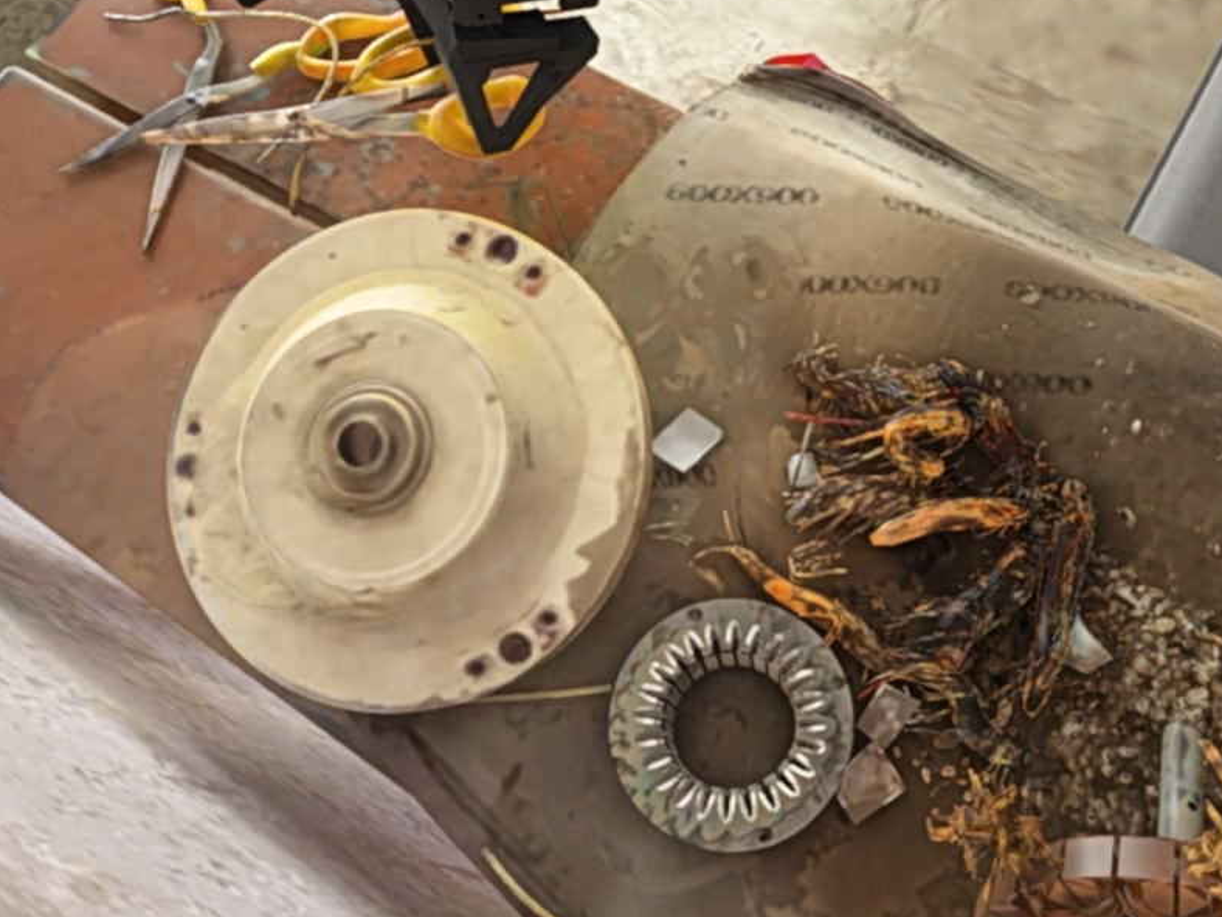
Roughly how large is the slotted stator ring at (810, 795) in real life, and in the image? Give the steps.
Physical size ≈ 9.2 cm
Opposite edges: (731, 599), (731, 851)
Size in pixels = 851 − 599 = 252 px
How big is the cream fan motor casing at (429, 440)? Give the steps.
Physical size ≈ 20.2 cm
Opposite edges: (228, 642), (586, 284)
Size in pixels = √((586 − 228)² + (642 − 284)²) = 506 px
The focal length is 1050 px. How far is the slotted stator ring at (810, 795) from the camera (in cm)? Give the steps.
Distance from the camera = focal length × physical size / size in pixels = 1050 × 9.2 / 252 = 38.3 cm
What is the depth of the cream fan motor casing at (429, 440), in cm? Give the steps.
Distance from the camera = focal length × physical size / size in pixels = 1050 × 20.2 / 506 = 41.9 cm
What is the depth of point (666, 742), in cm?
39.6
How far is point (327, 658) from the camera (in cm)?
41.2
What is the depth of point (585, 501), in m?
0.404
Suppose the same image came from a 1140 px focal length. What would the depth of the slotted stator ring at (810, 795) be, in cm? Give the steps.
Distance from the camera = focal length × physical size / size in pixels = 1140 × 9.2 / 252 = 41.6 cm
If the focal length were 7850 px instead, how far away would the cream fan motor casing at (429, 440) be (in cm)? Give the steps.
Distance from the camera = focal length × physical size / size in pixels = 7850 × 20.2 / 506 = 313.4 cm
